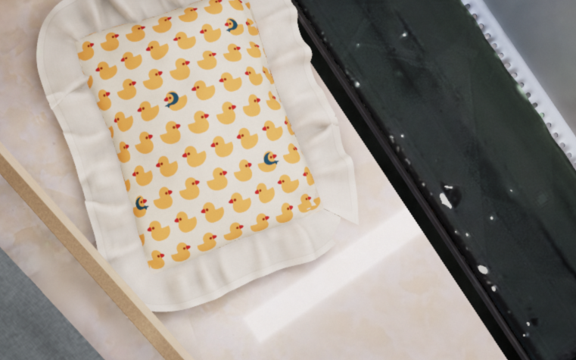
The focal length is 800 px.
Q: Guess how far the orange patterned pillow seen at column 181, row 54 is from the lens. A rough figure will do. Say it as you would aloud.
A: Twenty-four inches
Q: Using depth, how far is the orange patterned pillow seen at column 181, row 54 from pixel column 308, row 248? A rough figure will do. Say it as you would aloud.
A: Seven inches
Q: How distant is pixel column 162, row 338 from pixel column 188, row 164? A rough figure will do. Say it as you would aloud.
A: Five inches
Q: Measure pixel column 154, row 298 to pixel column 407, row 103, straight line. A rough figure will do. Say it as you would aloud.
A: Ten inches
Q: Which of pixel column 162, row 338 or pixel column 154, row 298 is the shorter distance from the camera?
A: Pixel column 162, row 338
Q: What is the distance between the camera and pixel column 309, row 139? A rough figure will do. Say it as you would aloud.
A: Twenty-six inches
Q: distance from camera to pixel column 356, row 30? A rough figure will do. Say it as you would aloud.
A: Twenty-seven inches
